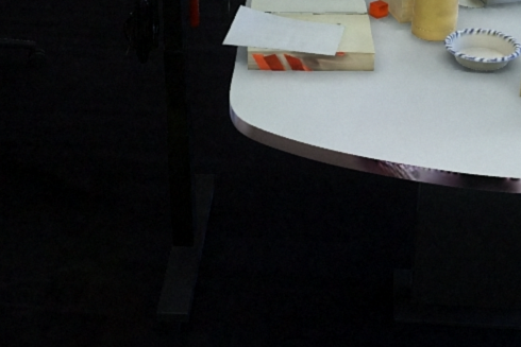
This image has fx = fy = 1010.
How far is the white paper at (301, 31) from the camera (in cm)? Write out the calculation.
True size: about 21.6 cm
Opposite edges: (231, 24), (341, 36)
Size in the image = sqrt((341 - 231)^2 + (36 - 24)^2) = 111 px
Depth = focal length * true size / size in the image = 1010 * 21.6 / 111 = 196.5 cm
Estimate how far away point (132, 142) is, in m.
3.14
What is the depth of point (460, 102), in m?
1.83
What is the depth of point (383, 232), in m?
2.76
